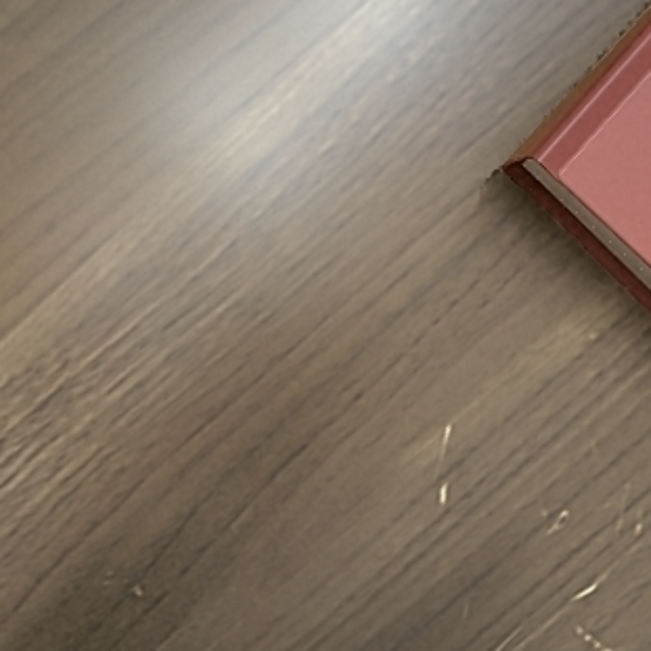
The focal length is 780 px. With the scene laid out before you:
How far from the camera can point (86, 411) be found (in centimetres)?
21.5

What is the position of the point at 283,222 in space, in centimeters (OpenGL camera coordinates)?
(-1.2, 2.7, -21.1)

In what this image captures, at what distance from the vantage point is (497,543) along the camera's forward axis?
22.9cm

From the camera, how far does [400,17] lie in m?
0.206

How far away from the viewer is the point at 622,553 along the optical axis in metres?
0.232

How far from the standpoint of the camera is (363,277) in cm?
21.5

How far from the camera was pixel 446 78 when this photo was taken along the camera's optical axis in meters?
0.209

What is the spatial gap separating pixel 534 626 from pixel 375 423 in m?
0.080

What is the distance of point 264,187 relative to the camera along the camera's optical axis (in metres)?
0.209

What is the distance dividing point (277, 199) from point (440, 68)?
54 mm

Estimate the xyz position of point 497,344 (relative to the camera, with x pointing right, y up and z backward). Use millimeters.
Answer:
(47, -6, -220)

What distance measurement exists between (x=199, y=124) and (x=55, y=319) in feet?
0.215

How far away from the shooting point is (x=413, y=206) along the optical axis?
0.698 ft

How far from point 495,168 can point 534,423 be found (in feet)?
0.236

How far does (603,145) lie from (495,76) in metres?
0.045

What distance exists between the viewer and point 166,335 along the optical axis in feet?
0.700

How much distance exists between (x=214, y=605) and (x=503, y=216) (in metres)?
0.139

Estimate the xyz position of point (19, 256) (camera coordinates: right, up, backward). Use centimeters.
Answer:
(-8.3, 1.8, -20.7)
